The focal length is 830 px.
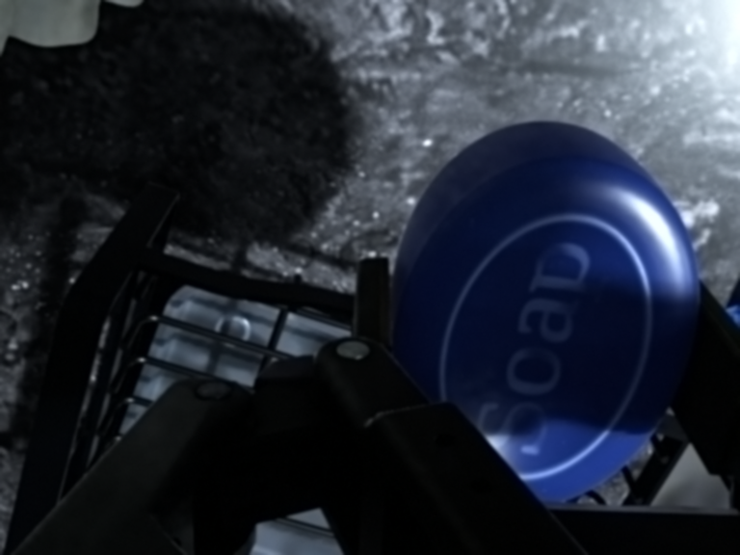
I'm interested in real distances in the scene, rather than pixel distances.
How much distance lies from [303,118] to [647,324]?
0.145 metres

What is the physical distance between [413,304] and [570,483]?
49mm

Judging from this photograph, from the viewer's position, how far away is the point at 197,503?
0.405 feet

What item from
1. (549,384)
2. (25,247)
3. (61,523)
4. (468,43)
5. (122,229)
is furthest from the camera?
(25,247)

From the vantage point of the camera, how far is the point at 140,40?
0.817ft

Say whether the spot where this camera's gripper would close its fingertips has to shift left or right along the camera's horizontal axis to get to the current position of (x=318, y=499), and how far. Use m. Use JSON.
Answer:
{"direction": "left", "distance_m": 0.039}

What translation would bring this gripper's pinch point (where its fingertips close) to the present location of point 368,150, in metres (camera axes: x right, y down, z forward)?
(-0.031, -0.045, 0.091)

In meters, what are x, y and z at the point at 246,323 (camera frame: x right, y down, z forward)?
(-0.042, 0.016, 0.285)

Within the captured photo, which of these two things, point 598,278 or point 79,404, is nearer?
point 598,278

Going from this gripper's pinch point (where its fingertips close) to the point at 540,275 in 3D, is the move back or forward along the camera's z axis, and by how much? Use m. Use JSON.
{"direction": "back", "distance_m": 0.027}

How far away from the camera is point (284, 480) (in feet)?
0.401

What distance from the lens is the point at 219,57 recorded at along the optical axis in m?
0.251

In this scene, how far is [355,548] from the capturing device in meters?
0.119

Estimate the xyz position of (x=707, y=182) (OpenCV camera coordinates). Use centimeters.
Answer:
(10.9, -3.1, 26.9)

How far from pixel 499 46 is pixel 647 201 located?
0.127 m

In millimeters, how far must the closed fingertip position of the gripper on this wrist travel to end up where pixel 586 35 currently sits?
114

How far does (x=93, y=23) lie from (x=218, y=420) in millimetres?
119

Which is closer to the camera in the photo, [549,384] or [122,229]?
[549,384]

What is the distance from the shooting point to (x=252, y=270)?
281mm

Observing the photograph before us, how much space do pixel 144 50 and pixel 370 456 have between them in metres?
0.184

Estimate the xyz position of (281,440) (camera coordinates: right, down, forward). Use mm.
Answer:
(-13, 23, 120)

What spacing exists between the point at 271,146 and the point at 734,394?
0.168 meters

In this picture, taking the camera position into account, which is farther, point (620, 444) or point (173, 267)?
point (173, 267)

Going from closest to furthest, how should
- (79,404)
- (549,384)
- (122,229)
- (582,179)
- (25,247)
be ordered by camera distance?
(582,179) < (549,384) < (79,404) < (122,229) < (25,247)

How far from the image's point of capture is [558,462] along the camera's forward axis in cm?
15.9

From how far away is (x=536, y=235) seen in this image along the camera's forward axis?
141 millimetres

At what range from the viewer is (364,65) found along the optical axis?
253 millimetres
